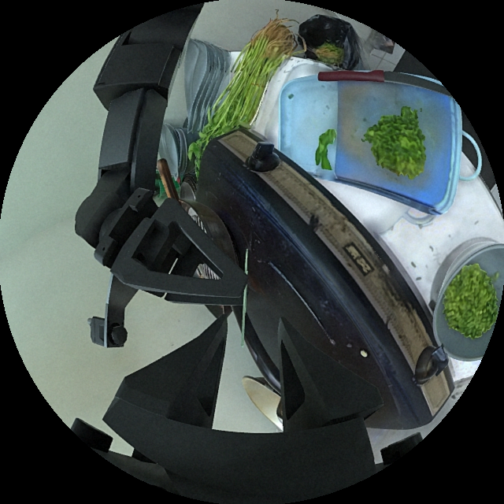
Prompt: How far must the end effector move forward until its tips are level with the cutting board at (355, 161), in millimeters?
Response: around 142 millimeters

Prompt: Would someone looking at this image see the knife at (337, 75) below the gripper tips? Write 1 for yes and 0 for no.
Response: 0

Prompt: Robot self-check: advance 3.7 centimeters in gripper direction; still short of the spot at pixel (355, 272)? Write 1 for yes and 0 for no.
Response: 1

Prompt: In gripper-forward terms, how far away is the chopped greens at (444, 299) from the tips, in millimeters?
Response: around 21 millimeters

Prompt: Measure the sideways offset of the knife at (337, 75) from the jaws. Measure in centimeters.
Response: 11.3 centimeters to the right

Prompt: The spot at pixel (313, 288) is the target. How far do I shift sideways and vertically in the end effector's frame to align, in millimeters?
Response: 76 millimeters to the right, then 42 millimeters down

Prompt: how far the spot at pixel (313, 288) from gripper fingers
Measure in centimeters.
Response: around 13.5 centimeters

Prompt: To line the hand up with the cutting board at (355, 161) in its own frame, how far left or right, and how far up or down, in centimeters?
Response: 13.6 centimeters to the right, then 12.8 centimeters up

